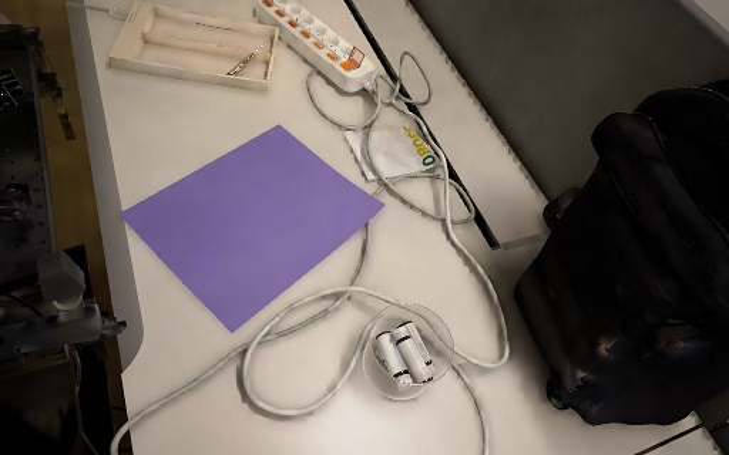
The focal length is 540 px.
Tell me the distance from the viewpoint to the small bottle at (402, 337).
A: 333 millimeters
B: 710 millimeters
C: 228 millimeters
D: 486 millimeters
-> B: 710 millimeters
For this image, determine the depth of the tray at (172, 49).
A: 1049 millimeters
B: 2091 millimeters
-> A: 1049 millimeters
Given the spot at (383, 115) and the spot at (691, 117), return the one farther from the camera.
A: the spot at (383, 115)
B: the spot at (691, 117)
-> A: the spot at (383, 115)
Calculate the distance from the white cables at (329, 394) to the purple mat at (262, 218).
A: 169 millimeters
B: 307 millimeters
-> B: 307 millimeters
What is the distance between the camera and the spot at (235, 383)?
A: 446 millimeters
B: 698 millimeters
C: 182 millimeters
D: 284 millimeters
-> B: 698 millimeters
Kindly provide the distance between the small bottle at (402, 337) and the tray at (172, 49).
A: 363 millimeters
B: 727 millimeters
C: 181 millimeters
-> B: 727 millimeters
In this image, is the purple mat at (262, 218) over 1000 millimeters away from the camera?
A: No
B: Yes
-> A: No
